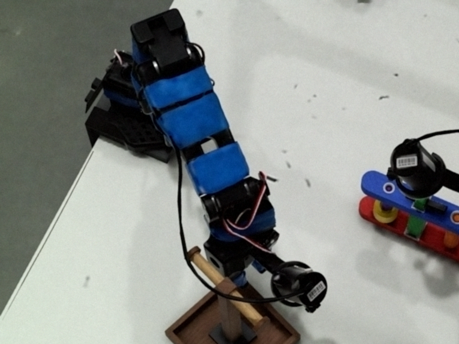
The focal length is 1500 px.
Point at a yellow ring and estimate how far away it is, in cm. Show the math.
Pixel: (393, 214)
Edge pixels: (373, 208), (395, 218)
Apparent span = √((395 − 373)² + (218 − 208)²) = 24 px
Real span ≈ 2.6 cm
Depth = focal length × real span / apparent span = 1500 × 2.6 / 24 = 162.5 cm
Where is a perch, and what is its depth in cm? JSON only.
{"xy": [219, 322], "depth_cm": 156.5}
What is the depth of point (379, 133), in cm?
165.0
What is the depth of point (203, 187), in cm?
139.2
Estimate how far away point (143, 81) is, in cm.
139.9
